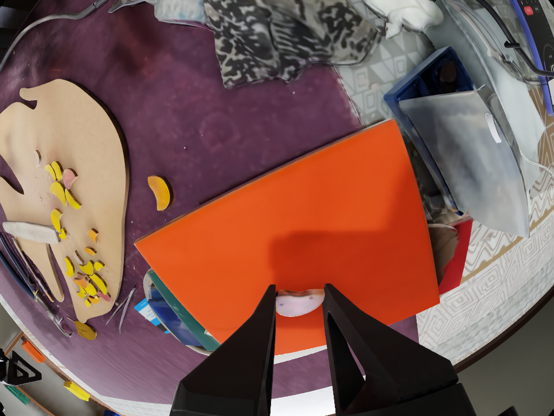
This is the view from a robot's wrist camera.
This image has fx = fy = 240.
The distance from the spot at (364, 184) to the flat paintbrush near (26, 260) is 44.8 centimetres.
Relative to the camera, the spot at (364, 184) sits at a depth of 10.4 centimetres.
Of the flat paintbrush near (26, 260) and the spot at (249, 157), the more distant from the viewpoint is the flat paintbrush near (26, 260).
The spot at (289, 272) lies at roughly 12.2 centimetres from the camera.
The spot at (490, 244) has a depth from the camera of 19.9 centimetres.
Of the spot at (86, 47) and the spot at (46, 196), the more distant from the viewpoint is the spot at (46, 196).
